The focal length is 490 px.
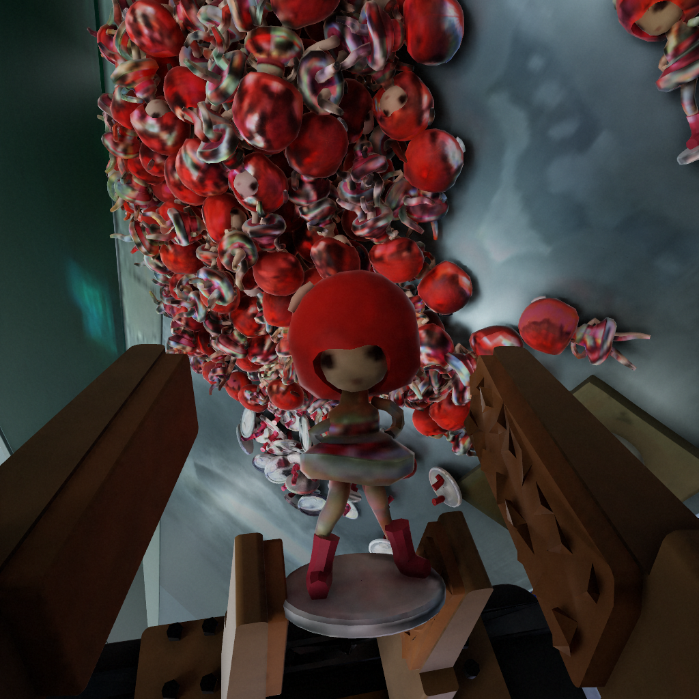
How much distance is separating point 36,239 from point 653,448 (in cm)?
47.5

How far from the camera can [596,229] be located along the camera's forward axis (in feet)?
0.55

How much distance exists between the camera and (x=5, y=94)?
327 millimetres

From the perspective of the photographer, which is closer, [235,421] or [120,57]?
[120,57]

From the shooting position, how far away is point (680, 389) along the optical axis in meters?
0.18

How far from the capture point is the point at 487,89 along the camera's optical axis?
0.16m

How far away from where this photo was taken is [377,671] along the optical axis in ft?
0.42

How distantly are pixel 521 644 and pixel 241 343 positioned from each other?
17.3 centimetres

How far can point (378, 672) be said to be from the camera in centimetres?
12.8

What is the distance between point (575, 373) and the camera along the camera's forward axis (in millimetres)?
203

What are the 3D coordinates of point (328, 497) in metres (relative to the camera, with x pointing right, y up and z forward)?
(-0.003, -0.022, 0.073)

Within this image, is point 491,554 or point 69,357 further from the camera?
point 69,357

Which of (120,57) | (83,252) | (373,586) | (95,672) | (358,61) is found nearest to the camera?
(373,586)

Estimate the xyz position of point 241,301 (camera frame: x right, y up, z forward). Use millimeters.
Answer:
(-53, 24, 240)

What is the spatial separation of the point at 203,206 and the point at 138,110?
0.04 meters

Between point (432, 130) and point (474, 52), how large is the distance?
2.6 centimetres

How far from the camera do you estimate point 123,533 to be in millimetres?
43

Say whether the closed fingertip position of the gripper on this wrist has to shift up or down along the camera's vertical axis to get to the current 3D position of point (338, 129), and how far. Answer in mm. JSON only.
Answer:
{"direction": "up", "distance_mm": 77}

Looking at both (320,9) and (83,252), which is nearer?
(320,9)

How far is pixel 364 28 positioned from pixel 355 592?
148mm

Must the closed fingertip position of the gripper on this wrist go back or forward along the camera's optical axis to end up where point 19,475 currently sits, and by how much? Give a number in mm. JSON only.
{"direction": "back", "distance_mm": 26}

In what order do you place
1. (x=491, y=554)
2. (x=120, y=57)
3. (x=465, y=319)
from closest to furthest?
(x=120, y=57) → (x=465, y=319) → (x=491, y=554)

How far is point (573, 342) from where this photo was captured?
183 millimetres

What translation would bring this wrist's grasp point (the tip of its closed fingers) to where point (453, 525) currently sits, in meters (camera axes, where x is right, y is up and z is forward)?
(0.020, -0.024, 0.016)

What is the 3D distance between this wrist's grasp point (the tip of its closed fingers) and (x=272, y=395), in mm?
198

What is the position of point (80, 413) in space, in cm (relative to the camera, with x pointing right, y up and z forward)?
(-2.6, -0.6, 4.8)

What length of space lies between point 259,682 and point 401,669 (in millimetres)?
40
